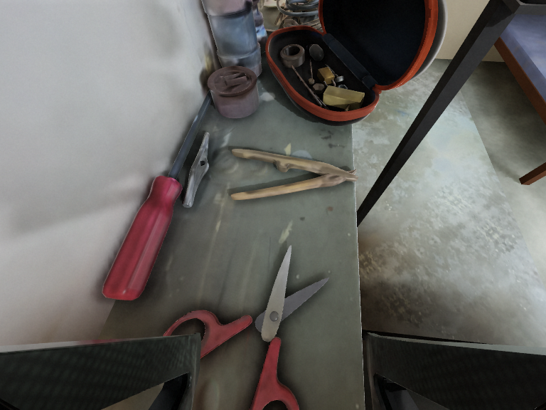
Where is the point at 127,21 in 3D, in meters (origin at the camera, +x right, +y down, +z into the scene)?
(-0.099, -0.126, 0.156)

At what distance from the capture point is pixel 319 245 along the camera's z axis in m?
0.18

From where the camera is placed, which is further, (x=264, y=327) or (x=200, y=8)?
(x=200, y=8)

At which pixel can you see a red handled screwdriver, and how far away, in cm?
(129, 270), 15.4 cm

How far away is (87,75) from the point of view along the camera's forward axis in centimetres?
13.3

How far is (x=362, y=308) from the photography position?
1.34 m

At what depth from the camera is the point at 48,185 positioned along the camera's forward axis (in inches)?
4.72

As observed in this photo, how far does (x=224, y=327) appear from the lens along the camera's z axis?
147mm

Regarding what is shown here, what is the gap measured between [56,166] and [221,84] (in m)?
0.17

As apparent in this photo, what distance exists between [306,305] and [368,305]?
1.46m

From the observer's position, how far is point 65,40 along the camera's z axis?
12.0cm

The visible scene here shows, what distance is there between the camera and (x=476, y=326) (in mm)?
1244

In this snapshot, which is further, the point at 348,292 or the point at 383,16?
the point at 383,16

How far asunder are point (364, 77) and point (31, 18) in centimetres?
25.3

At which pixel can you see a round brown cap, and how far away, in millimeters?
(239,100), 234 millimeters

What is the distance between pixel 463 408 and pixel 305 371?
0.13m

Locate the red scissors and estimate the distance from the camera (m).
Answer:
(267, 377), 0.132 m

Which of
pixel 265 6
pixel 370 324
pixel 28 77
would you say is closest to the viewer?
pixel 28 77

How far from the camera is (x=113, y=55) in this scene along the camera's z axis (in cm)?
14.8

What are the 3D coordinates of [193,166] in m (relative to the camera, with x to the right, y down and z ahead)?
(-0.075, -0.036, 0.213)
